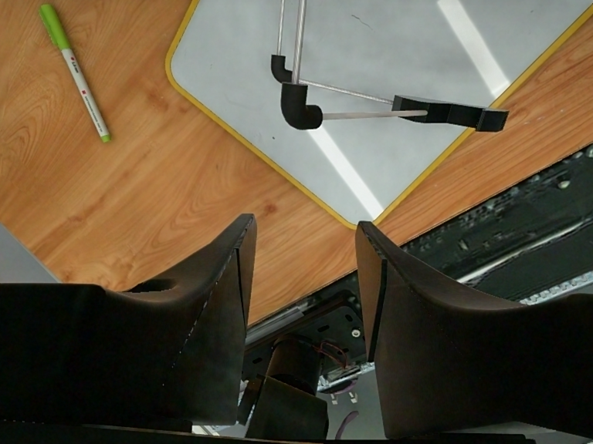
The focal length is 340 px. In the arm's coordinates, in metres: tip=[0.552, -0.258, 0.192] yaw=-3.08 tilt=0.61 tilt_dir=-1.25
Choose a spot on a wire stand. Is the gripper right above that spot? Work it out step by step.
Wire stand: at (293, 112)
Spot straight below the gripper: (346, 134)
Gap right in the picture ~ -0.011 m
Gap up in the picture ~ 0.040 m
Picture right, in the arm's axes = (cos(yaw), sin(yaw)) = (cos(-3.08), sin(-3.08)) = (-0.998, -0.062)
Picture up, in the arm's axes = (-sin(yaw), cos(yaw)) = (0.062, -0.998)
Move = gap right * picture right + gap up * picture up = -0.011 * (-0.998, -0.062) + 0.040 * (0.062, -0.998) = (0.013, -0.039) m
Target = tip + move = (0.552, -0.258) + (0.013, -0.039) = (0.565, -0.297) m
Distance to move = sqrt(0.013**2 + (-0.039)**2) = 0.041 m
Lined up (within 0.02 m)? 0.041 >= 0.02, so no
